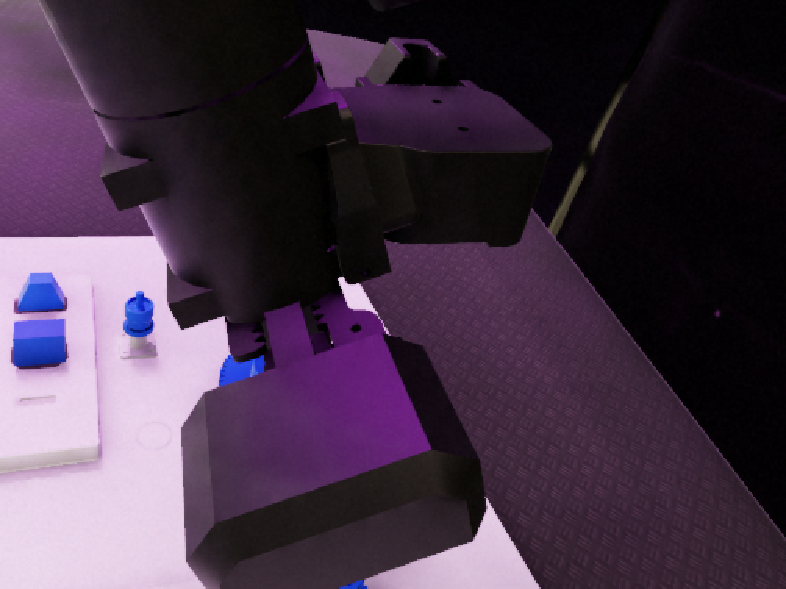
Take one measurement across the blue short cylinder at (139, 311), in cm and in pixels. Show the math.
Real span ≈ 2.4 cm
Edges: (139, 290), (139, 337)
Apparent span = 337 − 290 = 47 px
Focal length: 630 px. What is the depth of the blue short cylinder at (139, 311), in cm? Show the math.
Depth = focal length × real span ÷ apparent span = 630 × 2.4 ÷ 47 = 32.2 cm
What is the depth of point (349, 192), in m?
0.16
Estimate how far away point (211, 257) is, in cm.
16.1
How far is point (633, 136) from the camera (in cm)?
97.3
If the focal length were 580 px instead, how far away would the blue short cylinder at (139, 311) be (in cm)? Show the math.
Depth = focal length × real span ÷ apparent span = 580 × 2.4 ÷ 47 = 29.6 cm
